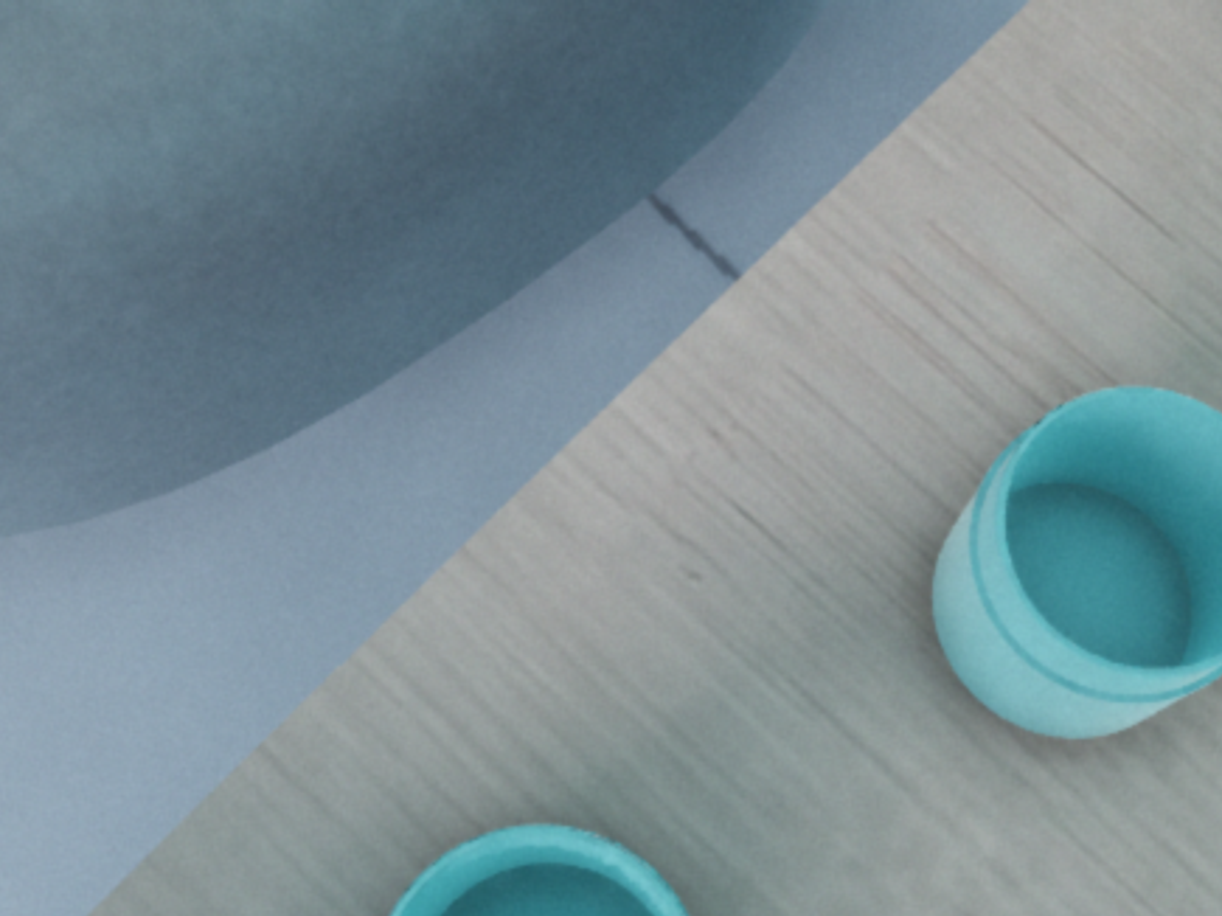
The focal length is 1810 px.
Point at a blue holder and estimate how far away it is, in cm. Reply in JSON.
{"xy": [1122, 568], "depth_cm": 34.0}
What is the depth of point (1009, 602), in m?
0.29
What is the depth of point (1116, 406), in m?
0.30
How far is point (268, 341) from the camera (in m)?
0.49
